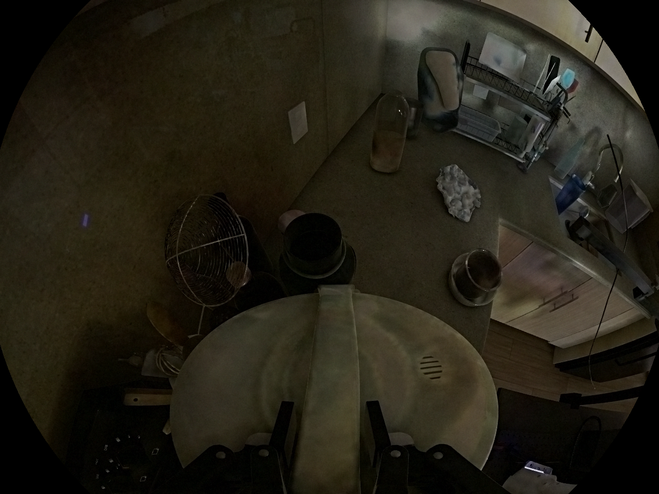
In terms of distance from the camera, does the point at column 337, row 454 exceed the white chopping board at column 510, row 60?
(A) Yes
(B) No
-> B
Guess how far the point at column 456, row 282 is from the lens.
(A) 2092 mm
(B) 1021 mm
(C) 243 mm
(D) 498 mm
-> D
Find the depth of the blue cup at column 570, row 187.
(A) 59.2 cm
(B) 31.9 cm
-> A
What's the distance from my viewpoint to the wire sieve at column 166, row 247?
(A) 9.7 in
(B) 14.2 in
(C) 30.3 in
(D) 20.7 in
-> A
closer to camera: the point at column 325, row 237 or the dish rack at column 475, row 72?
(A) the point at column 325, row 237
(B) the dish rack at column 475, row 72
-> A
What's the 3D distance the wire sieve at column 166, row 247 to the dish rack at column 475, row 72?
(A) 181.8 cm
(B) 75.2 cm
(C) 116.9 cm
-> C
